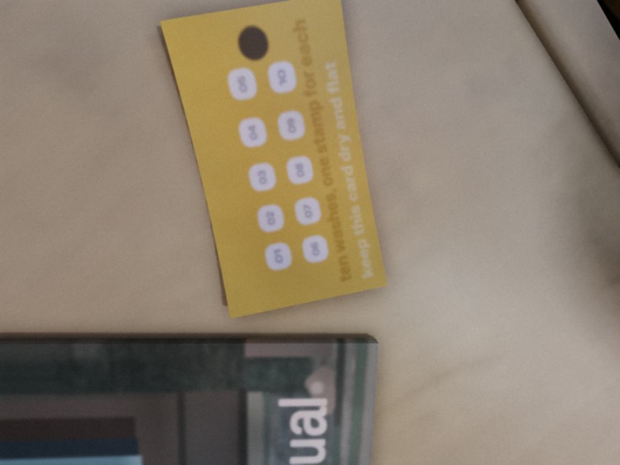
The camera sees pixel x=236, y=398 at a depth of 8 centimeters.
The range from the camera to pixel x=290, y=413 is 8 centimeters.
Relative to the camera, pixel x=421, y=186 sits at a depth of 8 centimeters.
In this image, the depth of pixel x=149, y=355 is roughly 8 centimeters.
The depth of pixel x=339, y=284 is 8 centimeters.
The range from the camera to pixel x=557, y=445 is 9 centimeters.
